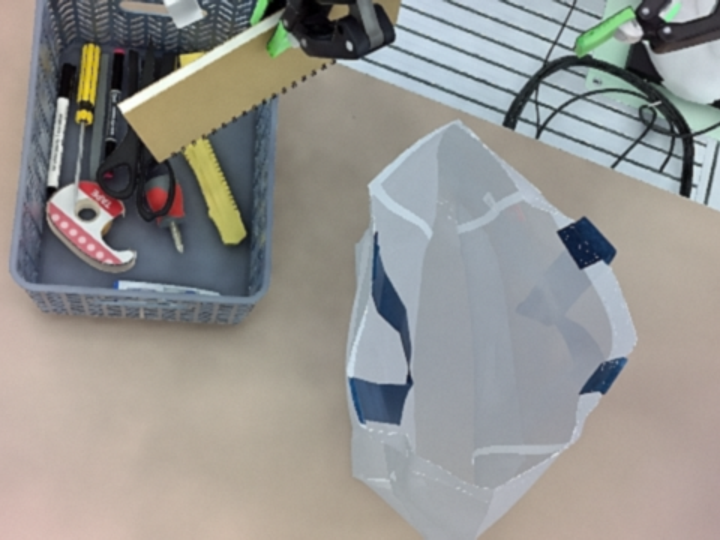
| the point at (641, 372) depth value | 103.9cm |
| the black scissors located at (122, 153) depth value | 94.1cm |
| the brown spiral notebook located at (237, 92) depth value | 68.7cm |
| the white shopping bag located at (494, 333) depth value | 95.5cm |
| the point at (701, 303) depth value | 107.3cm |
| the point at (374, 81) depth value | 106.2cm |
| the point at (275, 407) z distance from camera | 95.2cm |
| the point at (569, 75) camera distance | 126.3cm |
